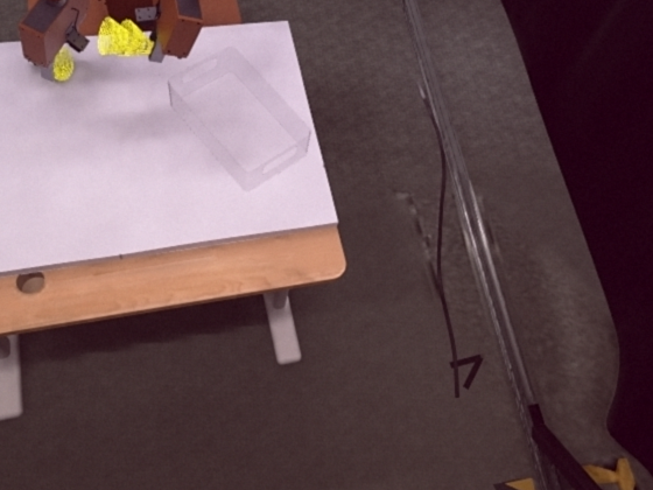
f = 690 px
> The yellow shuttlecock near (125, 35) or the clear plastic bin near (219, 107), farther from camera?
clear plastic bin
> Does the gap between the lens and the spot at (47, 302) exceed 0.6 m? Reply YES or NO.
YES
> Need to know how much deeper the spot at (255, 394) is than the spot at (39, 132). Give it in m. Just the number.
0.46
> Which lies at a shorter distance from the camera: the spot at (577, 426) or the spot at (50, 238)?
spot at (50, 238)
> what is distance of the spot at (492, 477) to the camera
Give it in m. Just the number.
1.72
> What is the distance between the yellow shuttlecock near (125, 35) and the clear plastic bin near (219, 107), measured point to point in m? Just the number.
0.24
> dist the spot at (492, 477) to the spot at (577, 426) in m? Just the number.
0.28
> Report the depth value at the spot at (472, 280). Give it in m. Just the number.
1.96
